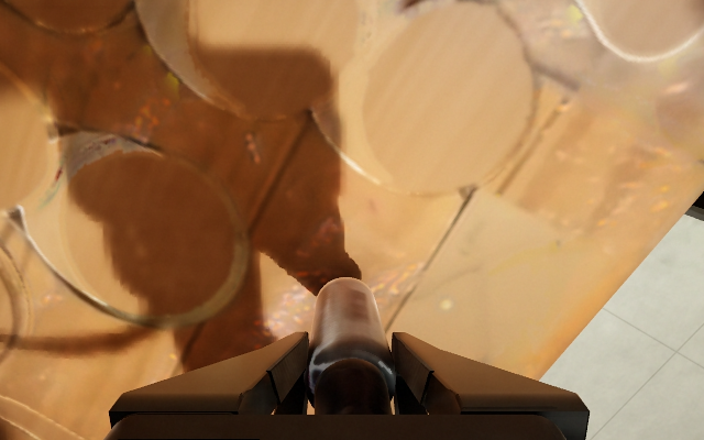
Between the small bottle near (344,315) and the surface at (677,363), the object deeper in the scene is the surface at (677,363).
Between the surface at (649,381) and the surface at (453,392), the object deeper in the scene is the surface at (649,381).
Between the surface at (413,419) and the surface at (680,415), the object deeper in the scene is the surface at (680,415).
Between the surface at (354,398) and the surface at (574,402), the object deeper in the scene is the surface at (354,398).
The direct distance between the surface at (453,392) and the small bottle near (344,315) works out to 3.0 in.
